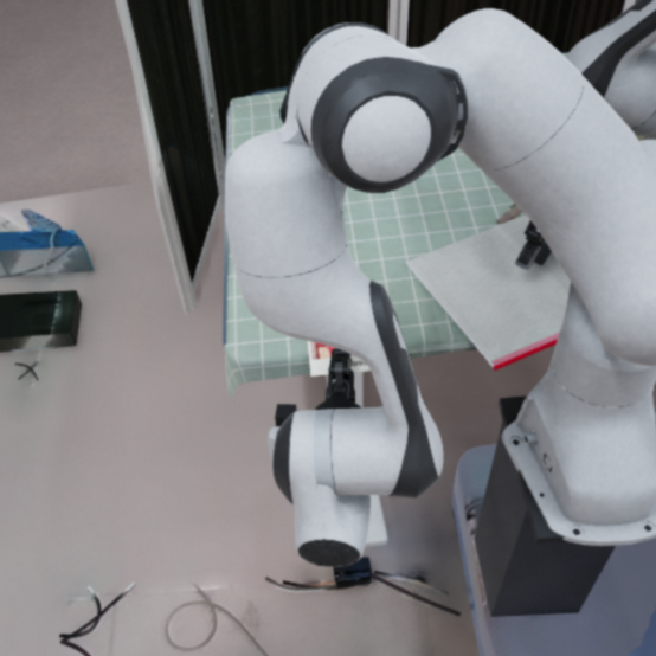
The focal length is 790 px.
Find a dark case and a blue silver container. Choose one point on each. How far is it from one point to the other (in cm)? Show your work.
Dark case: at (64, 308), depth ≈ 225.1 cm
Blue silver container: at (14, 248), depth ≈ 237.1 cm
Offset in the image plane ≈ 25.3 cm
Depth offset = 237.1 - 225.1 = 12.0 cm
Straight-line distance = √(offset in the image plane² + depth offset²) = √(25.3² + 12.0²) = 28.0 cm
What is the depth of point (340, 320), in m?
0.742
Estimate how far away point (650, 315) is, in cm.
67.7
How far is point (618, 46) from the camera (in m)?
0.949
